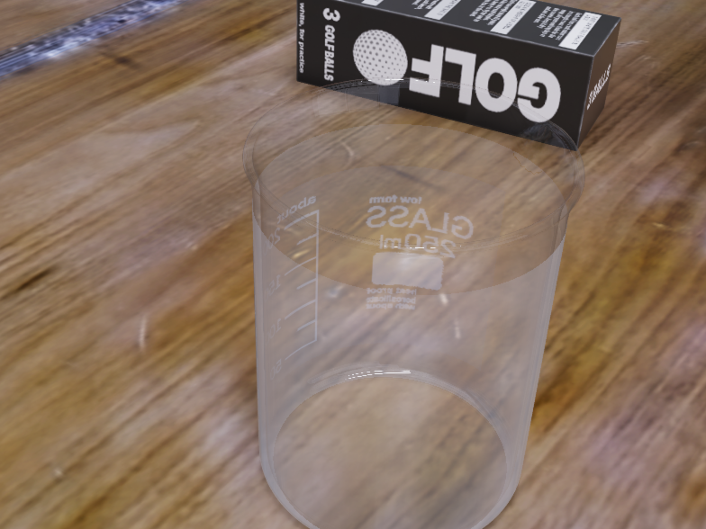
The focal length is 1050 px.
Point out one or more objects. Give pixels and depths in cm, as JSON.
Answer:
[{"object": "clear beaker", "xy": [455, 273], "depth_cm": 20.4}]

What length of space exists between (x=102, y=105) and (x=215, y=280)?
0.134 meters

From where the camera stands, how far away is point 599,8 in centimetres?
54.7

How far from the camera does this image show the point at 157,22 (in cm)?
51.2

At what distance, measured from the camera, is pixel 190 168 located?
1.318 feet

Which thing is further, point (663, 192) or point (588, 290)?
point (663, 192)

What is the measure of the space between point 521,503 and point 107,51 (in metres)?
0.309

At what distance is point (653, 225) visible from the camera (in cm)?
38.0

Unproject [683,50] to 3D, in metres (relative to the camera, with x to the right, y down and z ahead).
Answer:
(0.160, -0.104, 0.507)

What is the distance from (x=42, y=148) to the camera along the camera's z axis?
1.345 feet

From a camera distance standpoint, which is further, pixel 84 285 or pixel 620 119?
pixel 620 119

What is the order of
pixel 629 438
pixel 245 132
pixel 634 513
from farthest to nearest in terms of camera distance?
pixel 245 132, pixel 629 438, pixel 634 513

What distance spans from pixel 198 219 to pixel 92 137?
75mm

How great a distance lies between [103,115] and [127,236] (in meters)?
0.091

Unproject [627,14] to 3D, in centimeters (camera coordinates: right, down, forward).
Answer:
(14.2, -12.9, 54.1)

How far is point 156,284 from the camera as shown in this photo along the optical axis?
1.121ft

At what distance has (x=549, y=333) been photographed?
32.8 cm

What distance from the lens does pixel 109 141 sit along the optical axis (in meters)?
0.416
